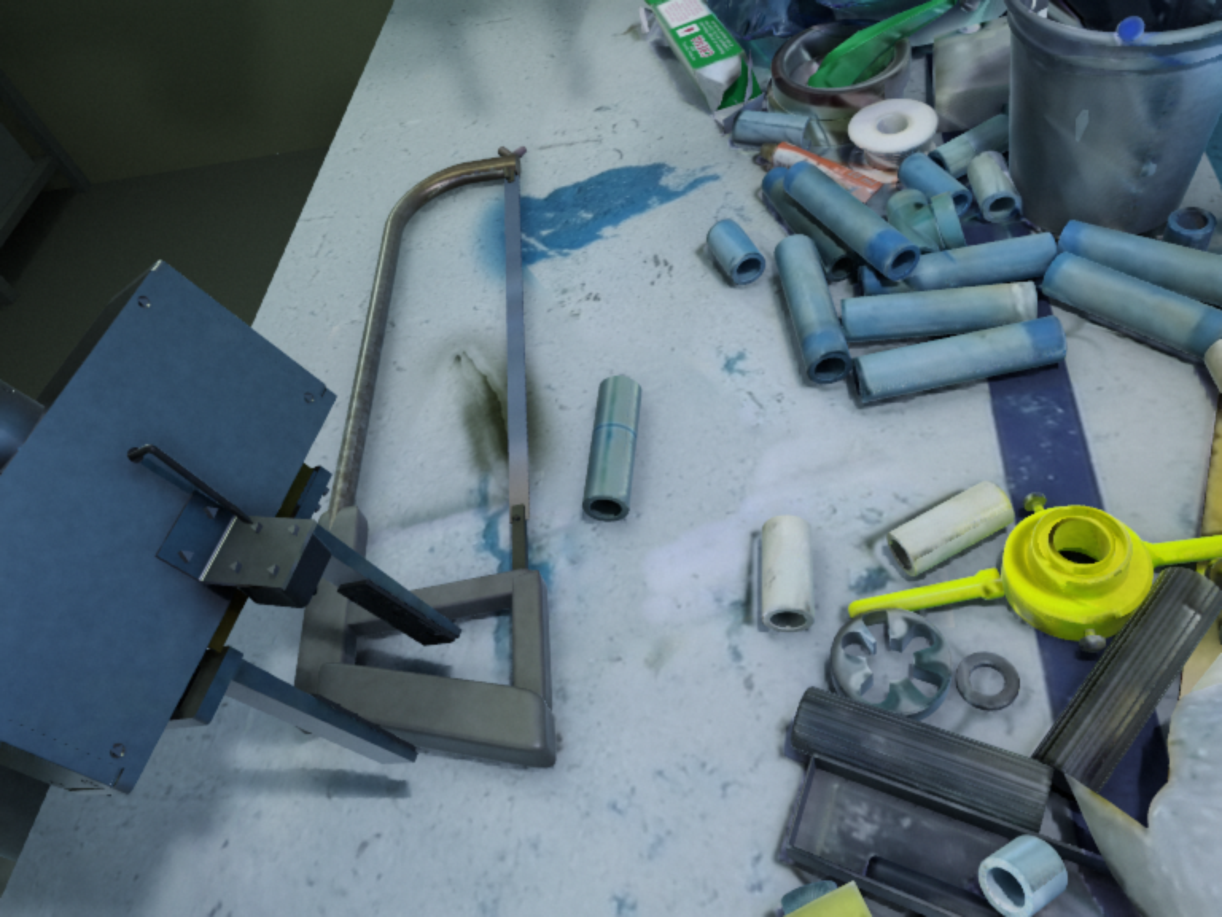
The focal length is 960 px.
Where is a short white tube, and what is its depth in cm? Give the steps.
Position in the image: (788, 615)
Opposite edges: (788, 514), (788, 632)
Span in pixels = 632 - 514 = 118 px
True span ≈ 5.4 cm
Depth = focal length × true span / span in pixels = 960 × 5.4 / 118 = 43.9 cm
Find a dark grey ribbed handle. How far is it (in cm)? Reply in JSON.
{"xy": [1186, 604], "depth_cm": 37.3}
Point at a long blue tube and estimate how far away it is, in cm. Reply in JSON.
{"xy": [839, 214], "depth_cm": 53.5}
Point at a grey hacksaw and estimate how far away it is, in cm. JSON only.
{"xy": [498, 714], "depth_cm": 41.4}
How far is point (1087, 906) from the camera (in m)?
0.34
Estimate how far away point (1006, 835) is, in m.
0.36
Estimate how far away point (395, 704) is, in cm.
42.8
